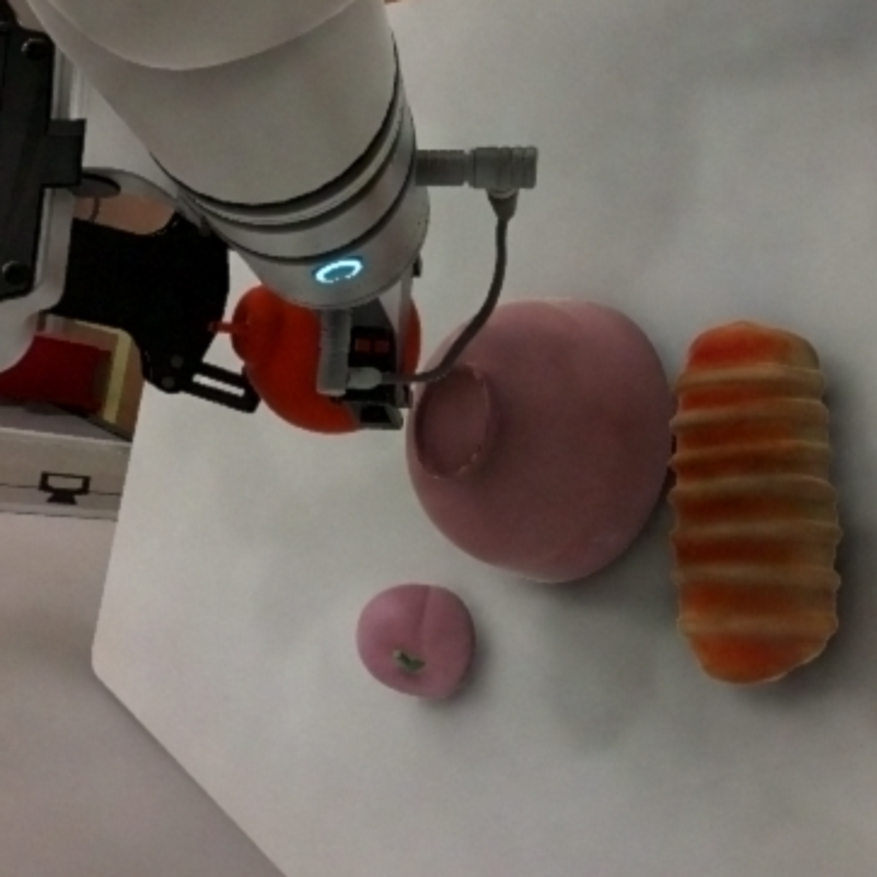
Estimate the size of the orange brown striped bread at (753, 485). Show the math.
Real span ≈ 14.1 cm
Opposite edges: (748, 321), (760, 683)
Apparent span = √((760 − 748)² + (683 − 321)²) = 362 px
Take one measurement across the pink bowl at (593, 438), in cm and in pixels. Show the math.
Real span ≈ 13.8 cm
Opposite edges: (538, 300), (538, 581)
Apparent span = 581 − 300 = 281 px
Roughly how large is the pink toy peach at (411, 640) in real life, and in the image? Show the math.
Real span ≈ 6.6 cm
Opposite edges: (355, 640), (475, 640)
Apparent span = 475 − 355 = 120 px
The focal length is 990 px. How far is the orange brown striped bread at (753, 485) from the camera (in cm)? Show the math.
Depth = focal length × real span / apparent span = 990 × 14.1 / 362 = 38.6 cm
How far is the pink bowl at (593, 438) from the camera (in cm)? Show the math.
Depth = focal length × real span / apparent span = 990 × 13.8 / 281 = 48.6 cm
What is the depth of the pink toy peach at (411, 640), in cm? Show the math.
Depth = focal length × real span / apparent span = 990 × 6.6 / 120 = 54.5 cm
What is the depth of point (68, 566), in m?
1.305
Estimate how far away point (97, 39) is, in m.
0.100
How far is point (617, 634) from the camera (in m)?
0.473
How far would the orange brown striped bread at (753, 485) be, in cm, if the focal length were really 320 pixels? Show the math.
Depth = focal length × real span / apparent span = 320 × 14.1 / 362 = 12.5 cm
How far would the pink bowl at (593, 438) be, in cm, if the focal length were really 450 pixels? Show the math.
Depth = focal length × real span / apparent span = 450 × 13.8 / 281 = 22.1 cm
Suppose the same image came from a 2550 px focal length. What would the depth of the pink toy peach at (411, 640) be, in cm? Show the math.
Depth = focal length × real span / apparent span = 2550 × 6.6 / 120 = 140.2 cm
